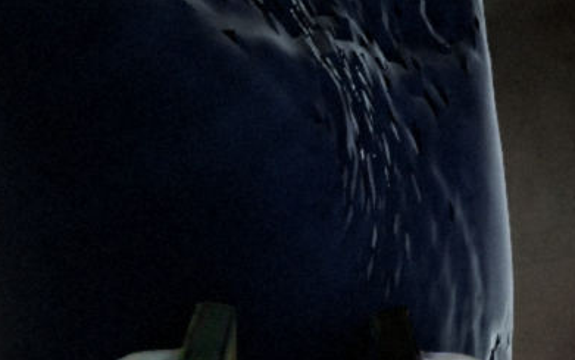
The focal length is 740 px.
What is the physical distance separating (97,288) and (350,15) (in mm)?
77

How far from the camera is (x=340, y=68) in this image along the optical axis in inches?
5.68

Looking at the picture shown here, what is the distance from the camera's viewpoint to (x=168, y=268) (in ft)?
0.440

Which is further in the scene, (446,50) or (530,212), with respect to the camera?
(530,212)

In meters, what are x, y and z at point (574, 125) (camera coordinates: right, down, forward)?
(0.128, -0.024, 0.328)

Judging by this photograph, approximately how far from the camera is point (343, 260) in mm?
127

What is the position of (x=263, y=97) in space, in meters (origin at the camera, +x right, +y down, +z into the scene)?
(-0.004, -0.015, 0.132)

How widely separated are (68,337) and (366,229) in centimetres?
6.3

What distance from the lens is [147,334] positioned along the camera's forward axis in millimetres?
137

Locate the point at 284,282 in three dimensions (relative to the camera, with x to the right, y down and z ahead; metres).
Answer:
(0.000, 0.017, 0.126)

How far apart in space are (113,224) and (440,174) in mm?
63

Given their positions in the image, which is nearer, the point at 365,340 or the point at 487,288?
the point at 365,340

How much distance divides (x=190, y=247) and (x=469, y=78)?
0.233 ft

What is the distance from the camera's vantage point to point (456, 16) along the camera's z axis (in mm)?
169

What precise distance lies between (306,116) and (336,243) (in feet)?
0.079

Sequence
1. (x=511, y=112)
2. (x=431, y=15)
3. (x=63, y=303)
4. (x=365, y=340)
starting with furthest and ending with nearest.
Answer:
(x=511, y=112) → (x=431, y=15) → (x=63, y=303) → (x=365, y=340)

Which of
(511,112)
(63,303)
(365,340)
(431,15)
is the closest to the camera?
(365,340)

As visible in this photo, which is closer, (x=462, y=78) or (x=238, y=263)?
(x=238, y=263)

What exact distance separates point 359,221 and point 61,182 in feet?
0.190

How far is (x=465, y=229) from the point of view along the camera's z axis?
145mm

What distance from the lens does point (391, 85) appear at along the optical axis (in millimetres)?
150

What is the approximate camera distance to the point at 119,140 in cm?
13.5

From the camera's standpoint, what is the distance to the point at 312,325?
4.94 inches
